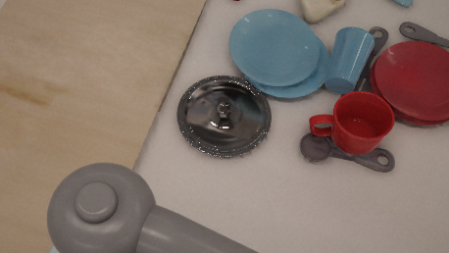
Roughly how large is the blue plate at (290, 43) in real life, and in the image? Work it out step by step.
Actual span: about 9.9 cm
Edge pixels: (229, 48), (319, 48)
Span in pixels = 319 - 229 = 90 px
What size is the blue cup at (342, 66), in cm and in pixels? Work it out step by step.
Actual span: about 7.0 cm
Edge pixels: (331, 91), (360, 28)
Span in pixels = sqrt((360 - 331)^2 + (91 - 28)^2) = 69 px
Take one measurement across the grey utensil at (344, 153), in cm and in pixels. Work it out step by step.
Actual span: about 9.4 cm
Edge pixels: (300, 144), (394, 165)
Span in pixels = sqrt((394 - 300)^2 + (165 - 144)^2) = 96 px
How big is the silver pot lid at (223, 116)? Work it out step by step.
Actual span: about 9.7 cm
Edge pixels: (176, 116), (271, 116)
Span in pixels = 271 - 176 = 95 px
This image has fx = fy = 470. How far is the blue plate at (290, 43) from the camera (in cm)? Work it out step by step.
Distance from the camera = focal length * actual span / span in pixels = 470 * 9.9 / 90 = 51.7 cm
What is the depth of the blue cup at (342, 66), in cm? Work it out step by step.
Distance from the camera = focal length * actual span / span in pixels = 470 * 7.0 / 69 = 47.7 cm
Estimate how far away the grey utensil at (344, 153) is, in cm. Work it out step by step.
Distance from the camera = focal length * actual span / span in pixels = 470 * 9.4 / 96 = 46.0 cm
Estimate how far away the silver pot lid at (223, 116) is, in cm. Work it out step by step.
Distance from the camera = focal length * actual span / span in pixels = 470 * 9.7 / 95 = 48.0 cm
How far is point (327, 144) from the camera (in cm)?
46.9
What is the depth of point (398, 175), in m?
0.461
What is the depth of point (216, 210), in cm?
44.2
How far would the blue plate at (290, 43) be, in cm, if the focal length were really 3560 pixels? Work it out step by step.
Distance from the camera = focal length * actual span / span in pixels = 3560 * 9.9 / 90 = 391.6 cm
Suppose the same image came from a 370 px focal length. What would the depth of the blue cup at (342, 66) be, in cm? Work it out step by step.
Distance from the camera = focal length * actual span / span in pixels = 370 * 7.0 / 69 = 37.5 cm
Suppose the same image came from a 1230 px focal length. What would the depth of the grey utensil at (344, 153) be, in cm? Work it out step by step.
Distance from the camera = focal length * actual span / span in pixels = 1230 * 9.4 / 96 = 120.4 cm
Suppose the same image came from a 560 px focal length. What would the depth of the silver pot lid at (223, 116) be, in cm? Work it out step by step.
Distance from the camera = focal length * actual span / span in pixels = 560 * 9.7 / 95 = 57.2 cm
